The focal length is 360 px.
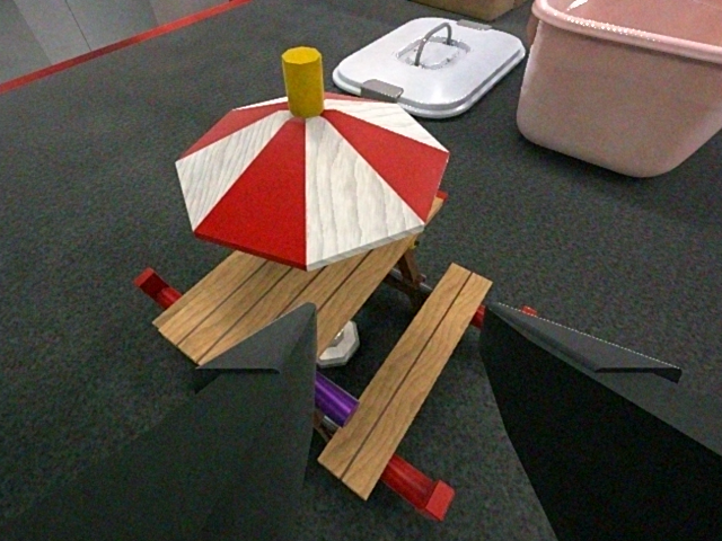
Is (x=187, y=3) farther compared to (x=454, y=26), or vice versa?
(x=187, y=3)

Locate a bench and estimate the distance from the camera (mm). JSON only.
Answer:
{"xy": [410, 382], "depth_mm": 220}

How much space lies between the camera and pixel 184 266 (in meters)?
0.34

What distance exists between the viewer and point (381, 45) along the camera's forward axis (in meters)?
0.61

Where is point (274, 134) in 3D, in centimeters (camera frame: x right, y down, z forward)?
(-3.3, -5.1, 13.6)

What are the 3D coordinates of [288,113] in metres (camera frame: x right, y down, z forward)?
(-0.029, -0.061, 0.140)

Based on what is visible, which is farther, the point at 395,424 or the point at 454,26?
the point at 454,26

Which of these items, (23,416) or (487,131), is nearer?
(23,416)

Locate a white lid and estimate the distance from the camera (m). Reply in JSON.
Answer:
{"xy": [456, 71], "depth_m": 0.551}

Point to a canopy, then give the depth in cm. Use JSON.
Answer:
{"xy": [276, 184], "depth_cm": 13.1}

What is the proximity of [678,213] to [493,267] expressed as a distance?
0.22 m

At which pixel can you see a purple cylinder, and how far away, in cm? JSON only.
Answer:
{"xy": [335, 397], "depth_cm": 17.4}

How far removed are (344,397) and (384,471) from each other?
56 mm

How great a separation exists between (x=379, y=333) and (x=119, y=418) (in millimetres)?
207

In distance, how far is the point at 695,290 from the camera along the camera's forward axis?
1.125ft

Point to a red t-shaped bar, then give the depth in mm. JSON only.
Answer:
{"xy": [413, 480], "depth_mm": 195}

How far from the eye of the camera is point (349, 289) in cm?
19.6

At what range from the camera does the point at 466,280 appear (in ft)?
0.88

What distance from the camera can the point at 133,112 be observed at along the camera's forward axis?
20.13 inches

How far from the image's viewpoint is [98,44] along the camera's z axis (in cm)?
103.6

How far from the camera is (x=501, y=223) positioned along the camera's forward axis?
0.39 m

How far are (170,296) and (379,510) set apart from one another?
0.664 feet
